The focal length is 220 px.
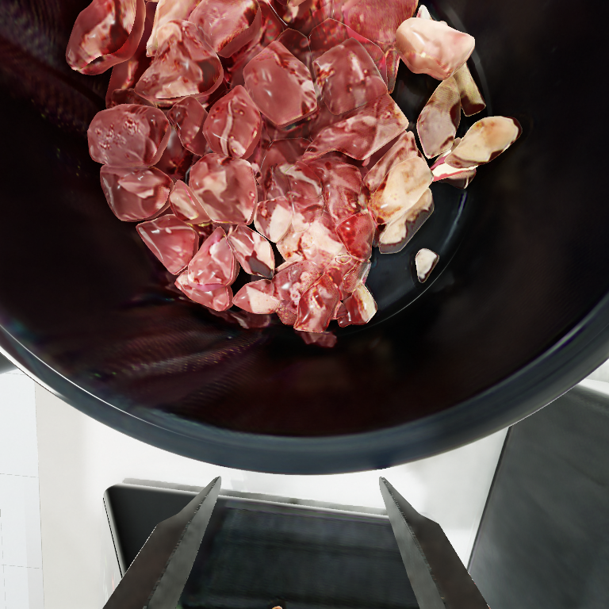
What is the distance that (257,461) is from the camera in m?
0.110

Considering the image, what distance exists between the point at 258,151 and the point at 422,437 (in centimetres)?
21.4

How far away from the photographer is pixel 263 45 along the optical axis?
15.6 centimetres

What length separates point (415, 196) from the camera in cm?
17.3

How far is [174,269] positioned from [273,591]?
0.838 feet

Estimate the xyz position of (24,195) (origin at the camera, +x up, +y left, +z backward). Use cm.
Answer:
(6.5, 16.7, -13.4)

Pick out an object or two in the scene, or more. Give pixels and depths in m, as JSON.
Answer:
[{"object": "pale meat chunk", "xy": [397, 197], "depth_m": 0.172}, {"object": "red meat chunk", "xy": [120, 35], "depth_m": 0.137}]

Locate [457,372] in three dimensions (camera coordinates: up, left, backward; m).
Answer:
(-0.040, -0.090, -0.132)

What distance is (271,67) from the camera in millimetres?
150

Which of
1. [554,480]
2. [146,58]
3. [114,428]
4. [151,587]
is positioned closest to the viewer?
[151,587]

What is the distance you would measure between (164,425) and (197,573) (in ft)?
0.513

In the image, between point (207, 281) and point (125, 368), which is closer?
point (125, 368)

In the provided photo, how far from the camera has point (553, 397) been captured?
0.106m

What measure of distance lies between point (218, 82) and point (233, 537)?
0.357 meters

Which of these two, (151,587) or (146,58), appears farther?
(146,58)

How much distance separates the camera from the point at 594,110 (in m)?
0.135

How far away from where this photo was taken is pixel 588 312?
0.110 m

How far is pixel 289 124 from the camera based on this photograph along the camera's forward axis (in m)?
0.170
